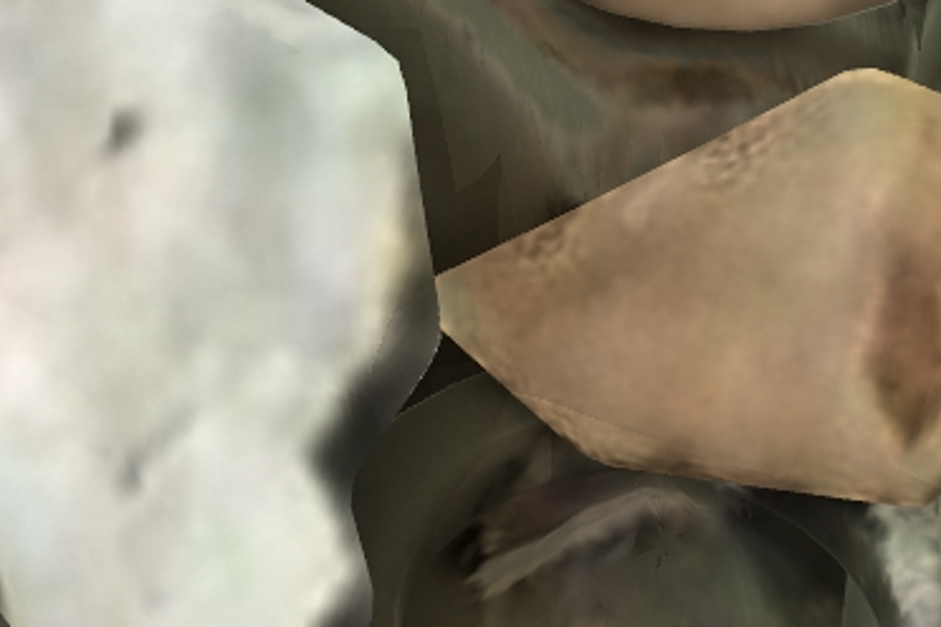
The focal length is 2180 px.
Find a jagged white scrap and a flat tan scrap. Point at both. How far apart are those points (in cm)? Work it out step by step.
Jagged white scrap: pixel (132, 438), depth: about 22.3 cm
Flat tan scrap: pixel (742, 312), depth: about 23.5 cm
Difference across the image: about 6.5 cm
Depth difference = 23.5 - 22.3 = 1.2 cm
Total distance = sqrt(difference across the image^2 + depth difference^2) = sqrt(6.5^2 + 1.2^2) = 6.6 cm
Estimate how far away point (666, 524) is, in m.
0.23
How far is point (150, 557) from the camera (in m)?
0.22
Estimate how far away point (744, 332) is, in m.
0.23
